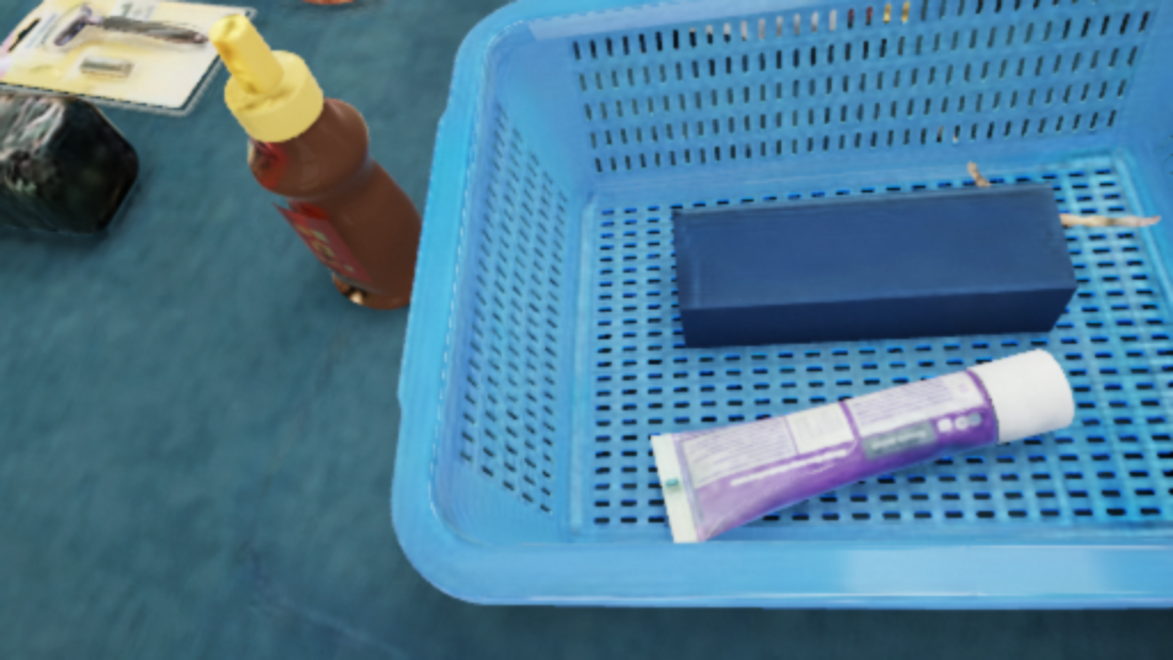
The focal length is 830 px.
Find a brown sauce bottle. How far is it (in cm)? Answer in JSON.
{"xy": [344, 175], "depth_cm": 35.8}
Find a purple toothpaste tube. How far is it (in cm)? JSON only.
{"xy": [819, 448], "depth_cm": 33.1}
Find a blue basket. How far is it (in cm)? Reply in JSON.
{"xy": [537, 83], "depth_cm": 39.6}
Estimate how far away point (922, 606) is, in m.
0.23
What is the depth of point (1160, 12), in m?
0.35
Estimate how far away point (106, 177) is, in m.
0.49
